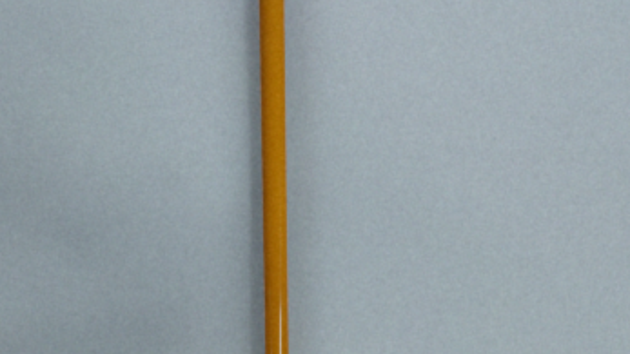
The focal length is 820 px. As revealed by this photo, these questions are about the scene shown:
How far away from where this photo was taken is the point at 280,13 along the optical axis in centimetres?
13.4

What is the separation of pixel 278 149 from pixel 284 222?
12 millimetres

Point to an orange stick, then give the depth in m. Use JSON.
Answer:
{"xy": [276, 49], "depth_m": 0.134}

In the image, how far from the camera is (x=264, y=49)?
135 millimetres

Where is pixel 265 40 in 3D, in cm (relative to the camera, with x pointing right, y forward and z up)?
(-0.8, 13.4, 2.2)

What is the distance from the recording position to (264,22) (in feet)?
0.440

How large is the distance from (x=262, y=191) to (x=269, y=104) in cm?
1.5

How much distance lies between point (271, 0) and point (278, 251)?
41 millimetres

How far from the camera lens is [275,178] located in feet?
0.448

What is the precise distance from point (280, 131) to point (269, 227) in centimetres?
1.6

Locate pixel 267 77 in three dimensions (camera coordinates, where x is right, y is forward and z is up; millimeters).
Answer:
(-8, 135, 16)

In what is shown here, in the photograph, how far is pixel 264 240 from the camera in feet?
0.455

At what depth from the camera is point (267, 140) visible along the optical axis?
13.6 cm

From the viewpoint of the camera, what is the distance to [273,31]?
0.134m

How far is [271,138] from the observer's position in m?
0.136
